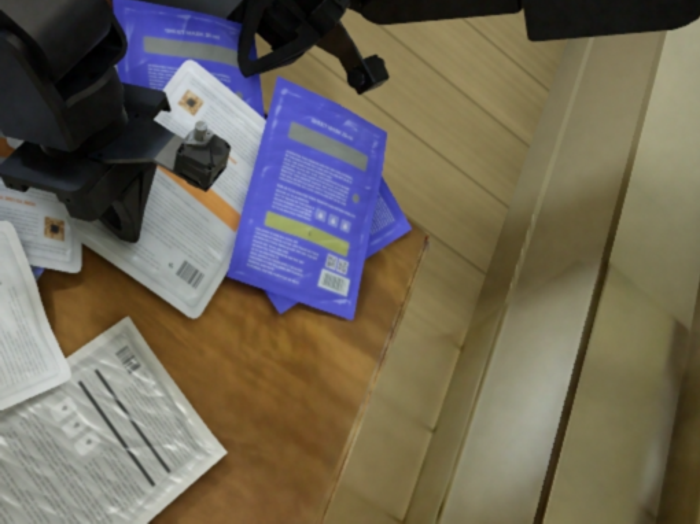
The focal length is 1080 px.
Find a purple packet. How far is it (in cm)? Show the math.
Location: (334, 147)
Edges: (289, 298), (337, 104)
Size in the image = √((337 - 289)² + (298 - 104)²) = 200 px
Actual size ≈ 16.8 cm
Depth = focal length · actual size / size in the image = 1080 · 16.8 / 200 = 90.7 cm
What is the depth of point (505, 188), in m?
2.162
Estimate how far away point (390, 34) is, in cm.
211.2
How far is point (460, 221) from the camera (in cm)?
205.7
